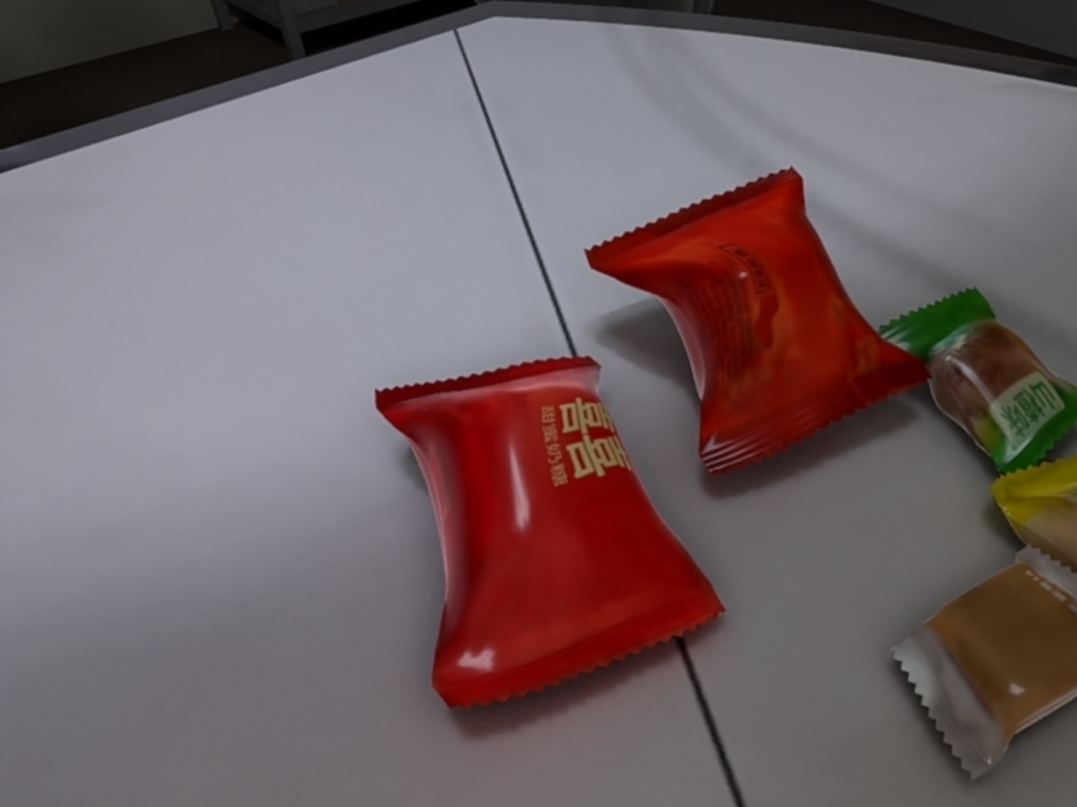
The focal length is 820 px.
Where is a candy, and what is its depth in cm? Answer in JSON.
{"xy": [1018, 383], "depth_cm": 16.1}
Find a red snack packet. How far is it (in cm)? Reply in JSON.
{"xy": [732, 249], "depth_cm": 15.5}
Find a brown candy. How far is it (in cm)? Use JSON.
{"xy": [1005, 682], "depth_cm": 11.7}
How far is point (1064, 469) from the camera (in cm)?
15.2
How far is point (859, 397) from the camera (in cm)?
15.6
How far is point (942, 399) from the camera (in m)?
0.168
